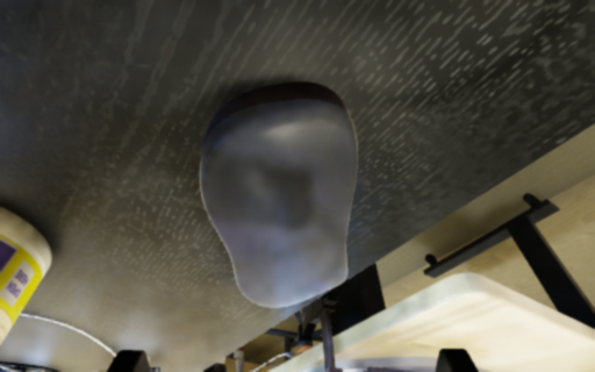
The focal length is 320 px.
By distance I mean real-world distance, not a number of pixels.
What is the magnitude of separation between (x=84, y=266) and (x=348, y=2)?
27.8cm

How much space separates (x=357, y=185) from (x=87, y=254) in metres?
0.217

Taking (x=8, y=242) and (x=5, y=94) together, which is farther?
(x=8, y=242)

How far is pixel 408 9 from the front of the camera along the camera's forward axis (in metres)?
0.131

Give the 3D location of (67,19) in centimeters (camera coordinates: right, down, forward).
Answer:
(-9.6, -7.0, 13.2)

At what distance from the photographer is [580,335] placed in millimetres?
314

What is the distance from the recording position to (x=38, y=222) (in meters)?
0.222

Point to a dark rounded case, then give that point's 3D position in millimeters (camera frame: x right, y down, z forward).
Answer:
[291,219], at (-3, 16, 156)

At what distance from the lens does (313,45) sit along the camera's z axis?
141mm

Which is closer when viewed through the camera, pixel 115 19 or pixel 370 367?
pixel 115 19

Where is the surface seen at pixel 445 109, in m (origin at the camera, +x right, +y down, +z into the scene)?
(0.077, -0.040, 0.165)

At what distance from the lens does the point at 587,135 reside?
3.510ft

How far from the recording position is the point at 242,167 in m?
0.133

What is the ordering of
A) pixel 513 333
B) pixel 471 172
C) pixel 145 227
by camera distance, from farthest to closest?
1. pixel 513 333
2. pixel 145 227
3. pixel 471 172

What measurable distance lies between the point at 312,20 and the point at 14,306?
252 millimetres

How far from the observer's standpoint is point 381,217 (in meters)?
0.225

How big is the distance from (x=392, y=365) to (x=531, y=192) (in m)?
1.248

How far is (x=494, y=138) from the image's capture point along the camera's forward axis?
7.02 inches
